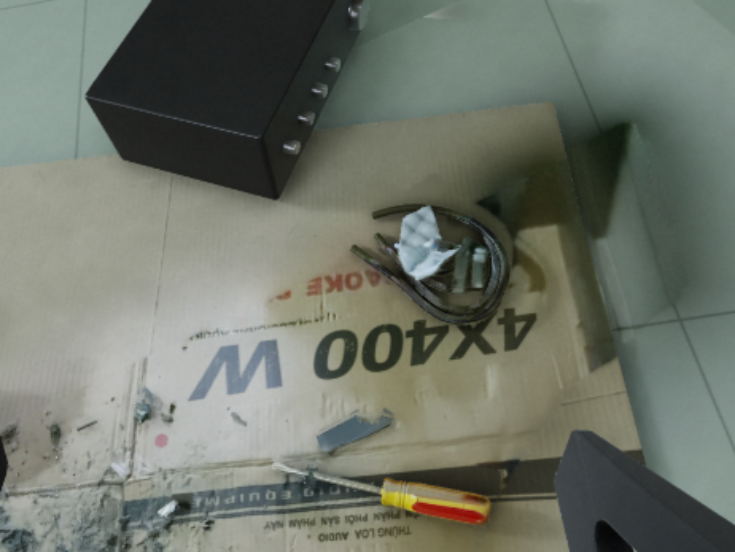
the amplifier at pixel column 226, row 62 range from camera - 602 mm
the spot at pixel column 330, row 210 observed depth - 653 mm
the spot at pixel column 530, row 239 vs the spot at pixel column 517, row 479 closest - the spot at pixel column 517, row 479
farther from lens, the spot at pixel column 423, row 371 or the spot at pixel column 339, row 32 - the spot at pixel column 339, row 32
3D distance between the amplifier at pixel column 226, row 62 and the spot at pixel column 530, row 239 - 354 mm
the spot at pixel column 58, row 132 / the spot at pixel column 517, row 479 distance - 647 mm
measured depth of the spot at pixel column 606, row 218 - 651 mm
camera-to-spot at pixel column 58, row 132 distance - 722 mm
